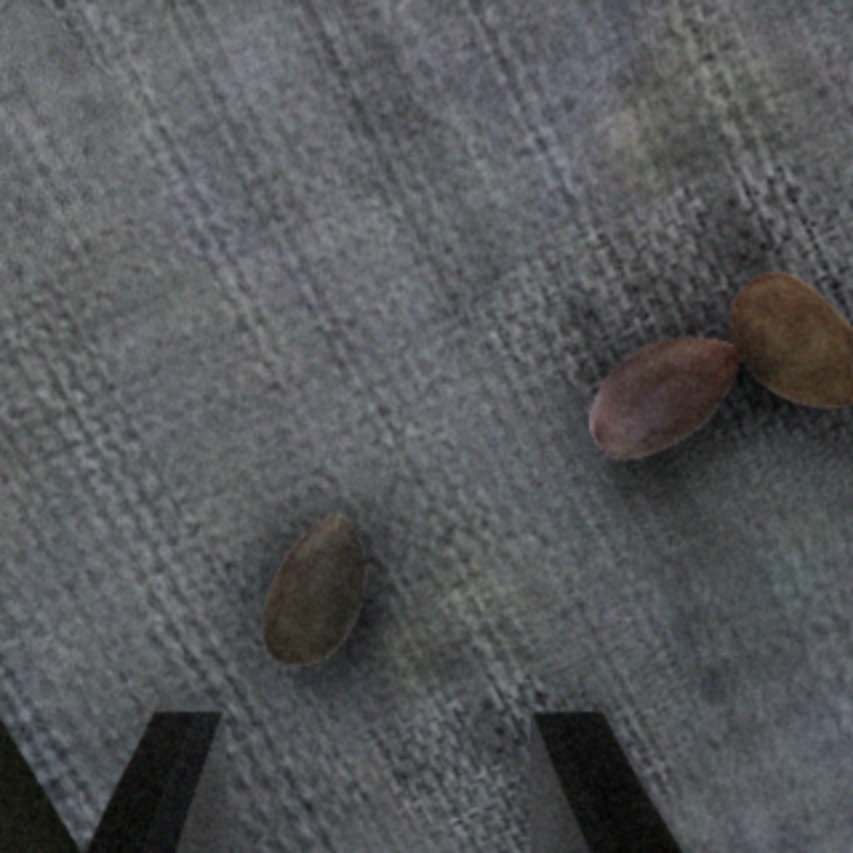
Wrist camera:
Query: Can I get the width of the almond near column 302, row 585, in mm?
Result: 10
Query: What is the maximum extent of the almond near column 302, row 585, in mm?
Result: 19
